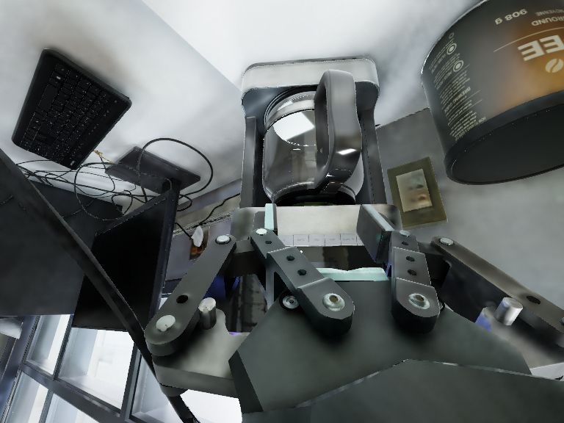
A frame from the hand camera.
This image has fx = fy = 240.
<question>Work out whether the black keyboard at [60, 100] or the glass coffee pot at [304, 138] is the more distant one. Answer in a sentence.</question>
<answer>For the black keyboard at [60, 100] versus the glass coffee pot at [304, 138], the deeper object is the black keyboard.</answer>
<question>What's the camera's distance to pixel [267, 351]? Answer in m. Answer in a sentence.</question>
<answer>The distance from the camera to pixel [267, 351] is 0.07 meters.</answer>
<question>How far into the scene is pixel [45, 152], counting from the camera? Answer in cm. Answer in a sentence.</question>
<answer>The z-distance from the camera to pixel [45, 152] is 72 centimeters.</answer>
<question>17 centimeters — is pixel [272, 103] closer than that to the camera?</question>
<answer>Nope.</answer>
